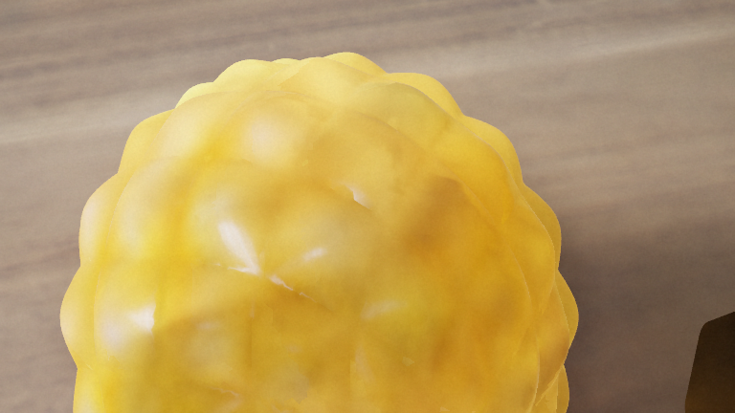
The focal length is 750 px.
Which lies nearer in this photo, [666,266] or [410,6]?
[666,266]

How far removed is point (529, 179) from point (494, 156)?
8.9cm

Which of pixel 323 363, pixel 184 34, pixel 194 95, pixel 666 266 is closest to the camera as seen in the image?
pixel 323 363

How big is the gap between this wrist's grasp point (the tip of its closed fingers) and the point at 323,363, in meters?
0.014

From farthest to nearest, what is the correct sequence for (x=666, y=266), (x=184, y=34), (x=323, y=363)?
1. (x=184, y=34)
2. (x=666, y=266)
3. (x=323, y=363)

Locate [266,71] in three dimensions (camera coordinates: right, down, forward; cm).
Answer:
(-1.7, -2.3, 12.5)

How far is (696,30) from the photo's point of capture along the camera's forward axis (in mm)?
231

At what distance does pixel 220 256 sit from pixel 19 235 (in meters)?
0.114

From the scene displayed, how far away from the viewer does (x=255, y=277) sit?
97 millimetres

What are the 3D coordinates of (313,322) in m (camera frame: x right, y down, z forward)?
(-0.007, 0.015, 0.094)

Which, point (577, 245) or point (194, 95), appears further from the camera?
point (577, 245)

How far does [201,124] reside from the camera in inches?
4.44

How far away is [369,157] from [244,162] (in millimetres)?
18

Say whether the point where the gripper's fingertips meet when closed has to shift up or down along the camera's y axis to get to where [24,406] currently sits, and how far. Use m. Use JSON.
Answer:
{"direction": "down", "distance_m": 0.028}

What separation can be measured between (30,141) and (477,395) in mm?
156

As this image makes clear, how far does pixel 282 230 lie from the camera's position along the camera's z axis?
0.322ft

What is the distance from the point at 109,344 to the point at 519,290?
57 millimetres

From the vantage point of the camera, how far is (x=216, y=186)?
0.101m

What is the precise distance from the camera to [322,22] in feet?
0.754

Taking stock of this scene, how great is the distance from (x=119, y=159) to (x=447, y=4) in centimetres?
11.1

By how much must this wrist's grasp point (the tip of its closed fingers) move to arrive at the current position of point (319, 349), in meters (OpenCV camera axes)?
(-0.003, 0.001, 0.014)

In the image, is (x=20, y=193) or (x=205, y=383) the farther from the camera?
(x=20, y=193)

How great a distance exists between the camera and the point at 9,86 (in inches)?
8.44

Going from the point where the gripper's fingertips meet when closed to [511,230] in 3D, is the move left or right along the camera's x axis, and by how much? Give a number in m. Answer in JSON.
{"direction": "right", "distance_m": 0.024}

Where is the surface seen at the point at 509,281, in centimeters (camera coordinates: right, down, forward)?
(2.0, 1.1, 10.4)

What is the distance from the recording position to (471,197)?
0.107 meters

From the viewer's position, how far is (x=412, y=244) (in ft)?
0.329
